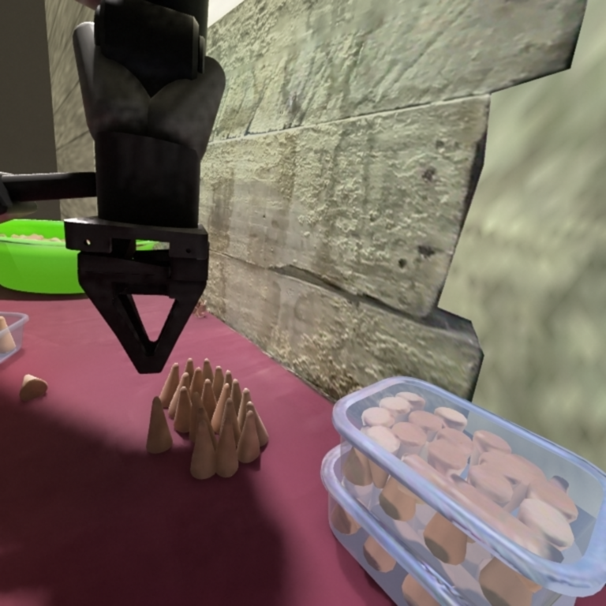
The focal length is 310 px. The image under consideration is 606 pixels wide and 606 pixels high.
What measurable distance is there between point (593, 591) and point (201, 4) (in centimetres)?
35.2

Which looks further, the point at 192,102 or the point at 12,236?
the point at 12,236

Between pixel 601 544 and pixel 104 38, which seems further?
pixel 104 38

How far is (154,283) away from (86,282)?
3.4 cm

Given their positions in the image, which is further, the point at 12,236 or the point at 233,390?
the point at 12,236

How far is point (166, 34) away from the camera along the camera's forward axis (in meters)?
0.17

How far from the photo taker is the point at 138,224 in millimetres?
172

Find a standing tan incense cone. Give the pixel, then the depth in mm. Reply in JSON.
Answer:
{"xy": [247, 453], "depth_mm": 228}

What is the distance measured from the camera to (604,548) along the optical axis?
111 mm

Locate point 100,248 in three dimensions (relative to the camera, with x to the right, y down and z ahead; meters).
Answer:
(-0.097, -0.026, 0.149)

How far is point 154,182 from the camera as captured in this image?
0.17m

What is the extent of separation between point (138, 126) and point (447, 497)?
229mm

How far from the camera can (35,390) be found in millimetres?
270

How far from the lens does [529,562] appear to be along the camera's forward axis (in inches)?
4.05

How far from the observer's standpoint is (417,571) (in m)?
0.14

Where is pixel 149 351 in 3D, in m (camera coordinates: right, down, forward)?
(-0.112, 0.035, 0.228)

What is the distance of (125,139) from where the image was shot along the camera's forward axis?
160mm

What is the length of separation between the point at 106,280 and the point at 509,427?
23.7cm
